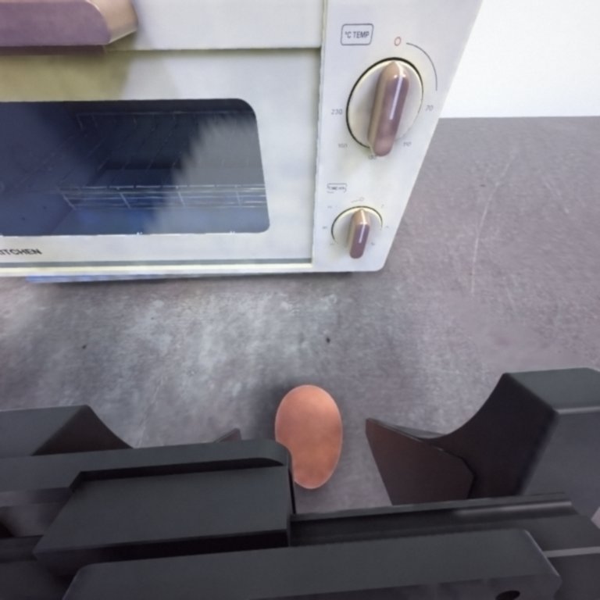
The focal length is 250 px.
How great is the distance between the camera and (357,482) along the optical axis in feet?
0.526

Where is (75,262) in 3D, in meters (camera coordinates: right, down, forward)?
(-0.201, -0.034, 0.223)

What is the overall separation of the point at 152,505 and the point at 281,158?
0.167 meters

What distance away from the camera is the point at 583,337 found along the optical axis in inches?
8.63

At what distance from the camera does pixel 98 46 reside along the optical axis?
0.106m

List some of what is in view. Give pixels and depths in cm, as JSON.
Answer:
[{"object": "brown egg", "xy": [314, 415], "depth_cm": 14.5}]

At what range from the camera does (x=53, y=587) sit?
0.097 ft

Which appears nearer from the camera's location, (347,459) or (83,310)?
(347,459)

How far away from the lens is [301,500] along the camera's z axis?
0.155 m

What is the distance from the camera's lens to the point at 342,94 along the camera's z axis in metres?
0.125

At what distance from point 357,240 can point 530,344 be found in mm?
182

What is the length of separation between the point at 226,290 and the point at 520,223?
36.7cm

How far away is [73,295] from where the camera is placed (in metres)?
0.251

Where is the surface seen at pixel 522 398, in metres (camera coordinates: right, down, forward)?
(0.042, 0.019, 0.047)

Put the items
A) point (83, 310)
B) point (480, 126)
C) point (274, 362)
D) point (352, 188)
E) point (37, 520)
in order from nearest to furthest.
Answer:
point (37, 520) → point (352, 188) → point (274, 362) → point (83, 310) → point (480, 126)

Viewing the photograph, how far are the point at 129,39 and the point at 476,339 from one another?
0.295 metres

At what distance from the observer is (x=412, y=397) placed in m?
0.191

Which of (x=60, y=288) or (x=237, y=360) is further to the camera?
(x=60, y=288)
